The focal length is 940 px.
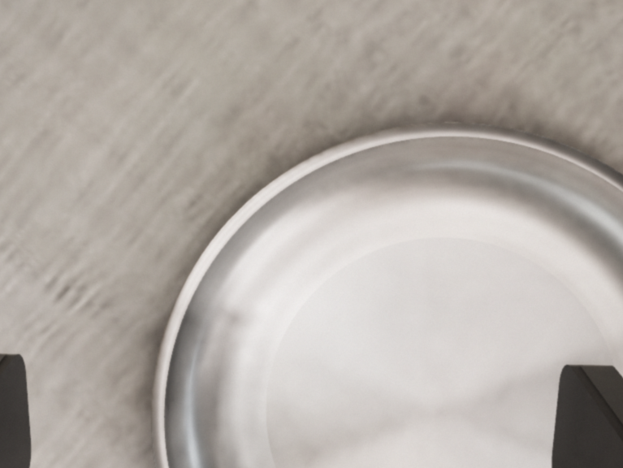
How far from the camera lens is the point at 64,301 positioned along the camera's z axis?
0.23 meters

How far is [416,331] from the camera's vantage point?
0.23 m

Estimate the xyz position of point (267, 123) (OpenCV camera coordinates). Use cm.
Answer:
(-1.1, -2.7, 23.1)

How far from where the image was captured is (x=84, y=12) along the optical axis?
23.1 cm

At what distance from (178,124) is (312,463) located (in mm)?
90

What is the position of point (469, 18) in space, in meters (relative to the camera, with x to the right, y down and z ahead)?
(0.038, -0.052, 0.230)

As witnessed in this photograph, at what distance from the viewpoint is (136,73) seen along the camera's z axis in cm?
23.1

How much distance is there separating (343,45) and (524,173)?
5.3cm

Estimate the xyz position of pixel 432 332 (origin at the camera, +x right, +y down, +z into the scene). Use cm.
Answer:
(3.0, 2.4, 23.0)

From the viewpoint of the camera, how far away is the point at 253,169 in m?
0.23

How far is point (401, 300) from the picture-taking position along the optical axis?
0.753 feet

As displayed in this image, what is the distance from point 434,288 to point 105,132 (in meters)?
0.09

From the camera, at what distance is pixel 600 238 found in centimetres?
22.5

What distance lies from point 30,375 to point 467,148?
0.397ft

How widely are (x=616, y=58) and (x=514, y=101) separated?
0.03m

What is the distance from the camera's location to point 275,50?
0.758 feet

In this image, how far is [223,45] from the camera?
231 mm
